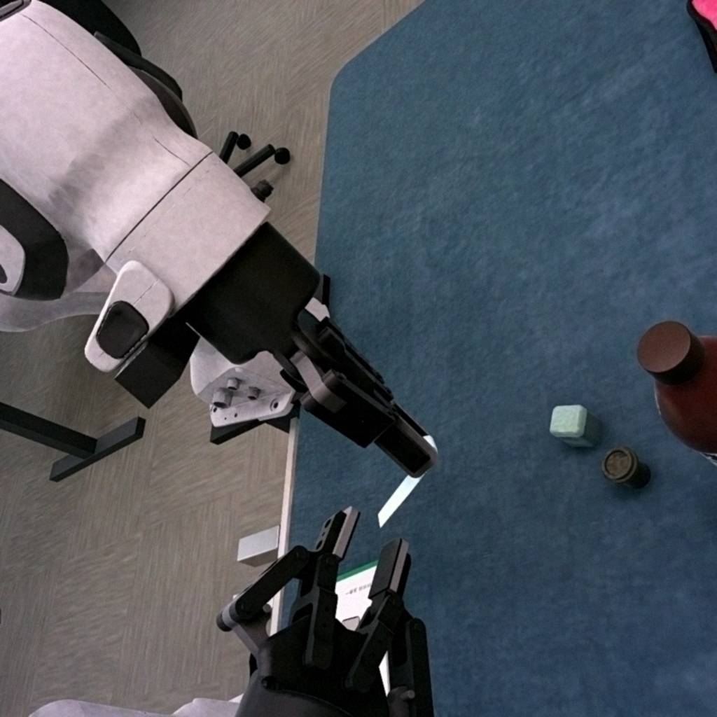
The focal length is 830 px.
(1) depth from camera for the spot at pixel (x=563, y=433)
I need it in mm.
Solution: 663
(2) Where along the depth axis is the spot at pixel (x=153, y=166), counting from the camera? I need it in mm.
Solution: 431
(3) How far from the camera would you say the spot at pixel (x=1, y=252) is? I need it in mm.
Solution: 475
